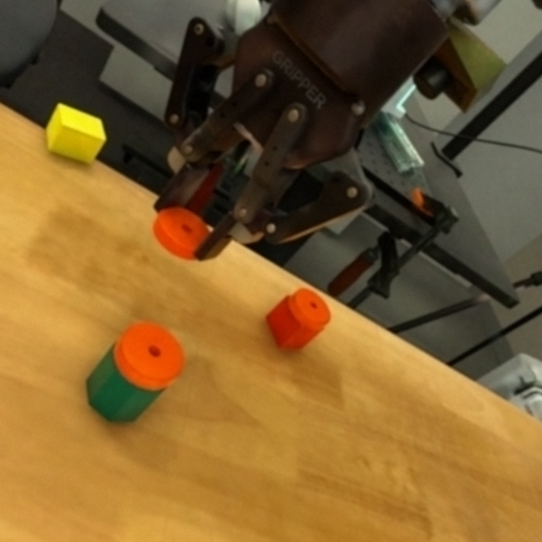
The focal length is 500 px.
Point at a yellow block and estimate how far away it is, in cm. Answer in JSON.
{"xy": [84, 143], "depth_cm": 39.2}
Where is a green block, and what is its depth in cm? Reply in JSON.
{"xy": [129, 402], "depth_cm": 26.5}
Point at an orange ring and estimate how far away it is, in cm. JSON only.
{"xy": [174, 230], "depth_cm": 29.3}
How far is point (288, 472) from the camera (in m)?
0.335
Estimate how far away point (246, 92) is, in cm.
25.3
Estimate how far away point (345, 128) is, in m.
0.241
